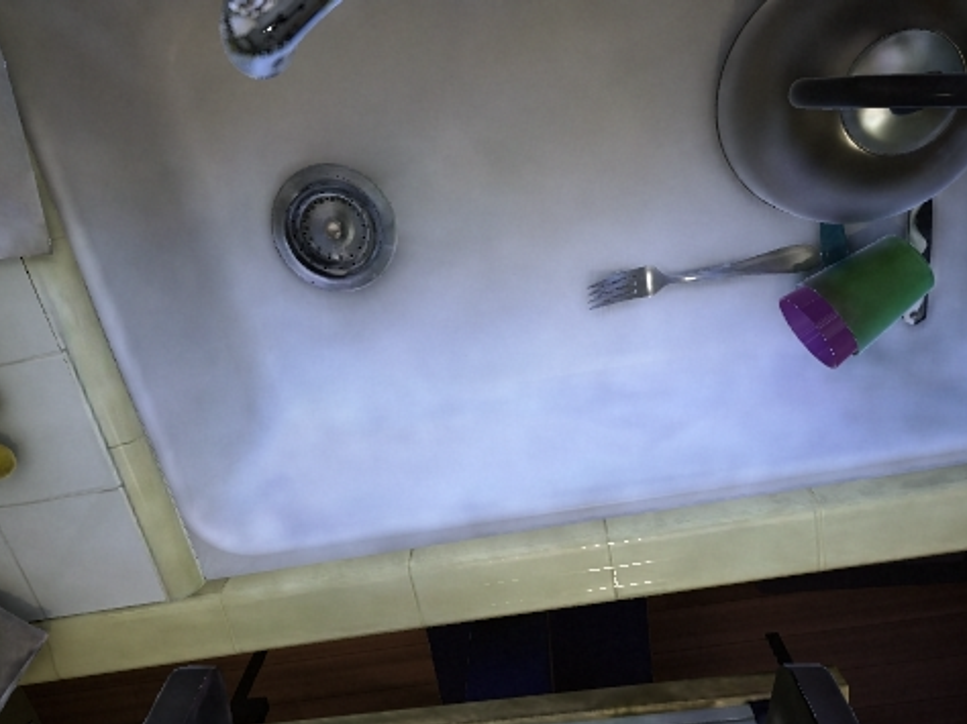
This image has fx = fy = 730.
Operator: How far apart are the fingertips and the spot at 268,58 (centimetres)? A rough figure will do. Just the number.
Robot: 24
